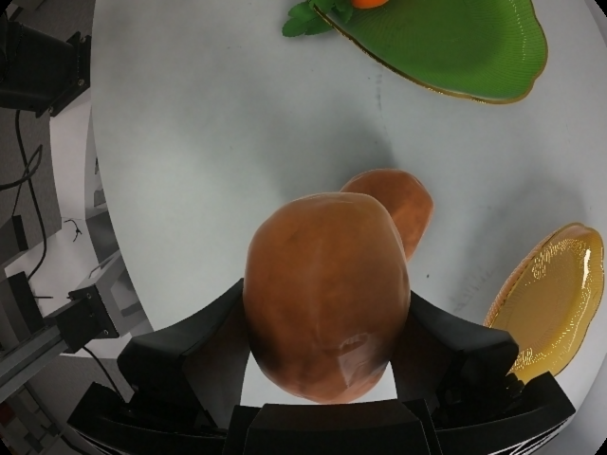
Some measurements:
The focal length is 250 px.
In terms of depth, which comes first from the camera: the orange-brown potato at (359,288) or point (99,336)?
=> Of the orange-brown potato at (359,288) and point (99,336), the shallower in depth is the orange-brown potato at (359,288).
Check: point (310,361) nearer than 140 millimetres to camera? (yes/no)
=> Yes
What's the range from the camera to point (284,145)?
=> The image puts point (284,145) at a depth of 187 millimetres.
